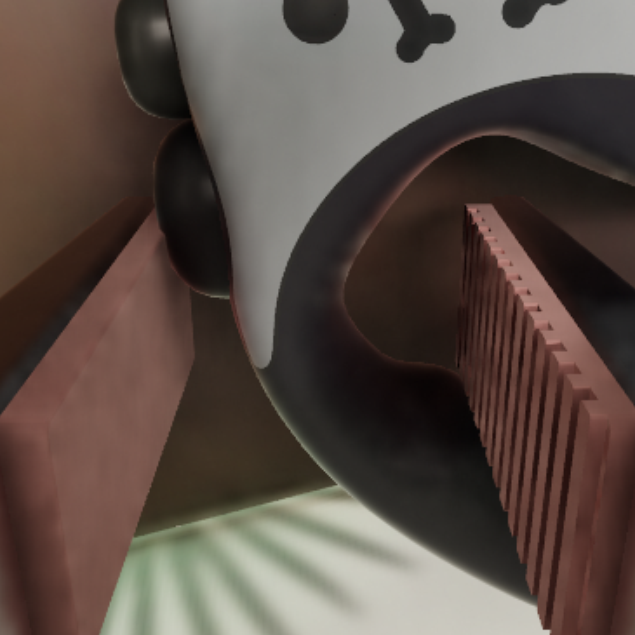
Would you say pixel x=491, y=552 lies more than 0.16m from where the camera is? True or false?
False
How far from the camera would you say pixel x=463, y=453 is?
0.101m
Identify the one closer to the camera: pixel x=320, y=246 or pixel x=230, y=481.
Pixel x=320, y=246
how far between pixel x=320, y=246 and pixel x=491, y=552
0.043m
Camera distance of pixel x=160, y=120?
0.128m
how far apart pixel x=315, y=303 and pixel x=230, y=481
0.071m
